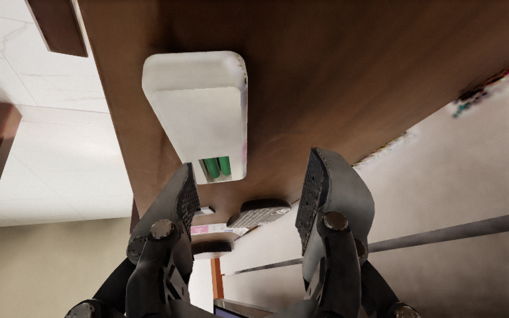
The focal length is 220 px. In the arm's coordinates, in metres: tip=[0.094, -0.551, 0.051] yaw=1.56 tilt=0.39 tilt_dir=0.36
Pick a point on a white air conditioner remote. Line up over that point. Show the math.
White air conditioner remote: at (191, 101)
Going straight down, the gripper lands at: (243, 124)
Offset right in the image ≈ -0.026 m
Offset up in the image ≈ 0.028 m
Image right, in the arm's axes = (cos(yaw), sin(yaw)) = (cos(1.56), sin(1.56)) = (0.011, 1.000)
Image up, in the arm's axes = (-sin(yaw), cos(yaw)) = (-1.000, 0.011)
Move = offset right × image right + offset up × image up = -0.026 × (0.011, 1.000) + 0.028 × (-1.000, 0.011) = (-0.028, -0.026) m
New position = tip + move = (0.094, -0.551) + (-0.028, -0.026) = (0.066, -0.577) m
Length of the move = √((-0.028)² + (-0.026)²) = 0.038 m
Lined up already (within 0.02 m)? 0.038 ≥ 0.02, so no
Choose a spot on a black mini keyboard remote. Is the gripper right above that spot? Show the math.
Black mini keyboard remote: at (269, 208)
Going straight down, the gripper lands at: (243, 124)
Offset right in the image ≈ 0.030 m
Offset up in the image ≈ -0.235 m
Image right, in the arm's axes = (cos(yaw), sin(yaw)) = (cos(1.56), sin(1.56)) = (0.011, 1.000)
Image up, in the arm's axes = (-sin(yaw), cos(yaw)) = (-1.000, 0.011)
Move = offset right × image right + offset up × image up = 0.030 × (0.011, 1.000) + (-0.235) × (-1.000, 0.011) = (0.235, 0.027) m
New position = tip + move = (0.094, -0.551) + (0.235, 0.027) = (0.329, -0.524) m
Length of the move = √(0.235² + 0.027²) = 0.237 m
Lined up (within 0.02 m)? 0.237 ≥ 0.02, so no
